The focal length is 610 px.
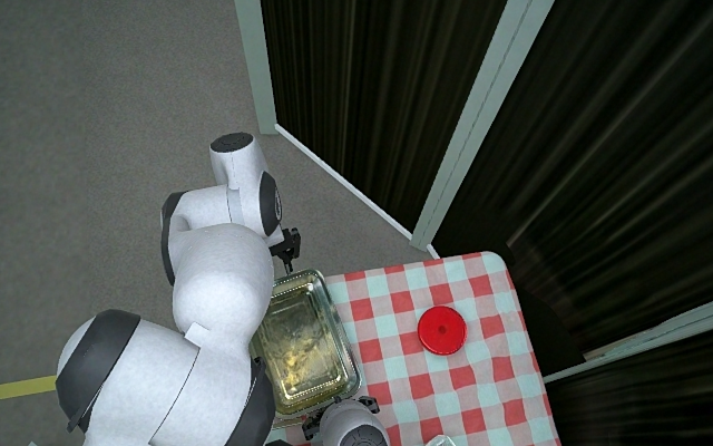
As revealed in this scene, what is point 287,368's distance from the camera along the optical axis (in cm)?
115.5

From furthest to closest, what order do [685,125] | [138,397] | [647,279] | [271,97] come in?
1. [271,97]
2. [647,279]
3. [685,125]
4. [138,397]

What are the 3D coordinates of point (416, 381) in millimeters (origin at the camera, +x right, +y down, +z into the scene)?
(114, 304, 1162)

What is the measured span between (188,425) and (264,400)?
78 mm

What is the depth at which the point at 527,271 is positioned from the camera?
1424mm

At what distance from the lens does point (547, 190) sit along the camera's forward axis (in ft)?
3.852

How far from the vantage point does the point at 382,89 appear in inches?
55.94

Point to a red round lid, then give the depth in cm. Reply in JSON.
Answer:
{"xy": [441, 331], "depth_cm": 118.5}

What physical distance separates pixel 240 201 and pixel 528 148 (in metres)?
0.574

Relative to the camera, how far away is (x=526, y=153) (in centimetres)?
117.8

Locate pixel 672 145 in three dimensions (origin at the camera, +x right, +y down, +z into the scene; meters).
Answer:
(0.435, -0.107, 0.836)

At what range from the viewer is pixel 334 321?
1.175m

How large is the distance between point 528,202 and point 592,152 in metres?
0.276

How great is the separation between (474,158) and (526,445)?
0.619m

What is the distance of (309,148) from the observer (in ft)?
6.713

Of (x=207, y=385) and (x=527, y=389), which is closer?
(x=207, y=385)

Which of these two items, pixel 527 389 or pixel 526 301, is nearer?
pixel 527 389

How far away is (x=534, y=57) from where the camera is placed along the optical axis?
1.013m
